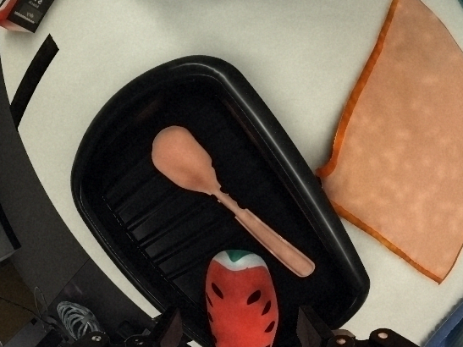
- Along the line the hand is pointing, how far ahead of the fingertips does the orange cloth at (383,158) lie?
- Around 0.011 meters to go.
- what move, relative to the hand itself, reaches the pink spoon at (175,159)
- Move 0.041 meters to the left, 0.104 meters up and 0.007 meters forward.
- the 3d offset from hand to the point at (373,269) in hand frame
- The fingertips need to go 0.131 meters to the right, 0.007 meters up and 0.043 meters forward.
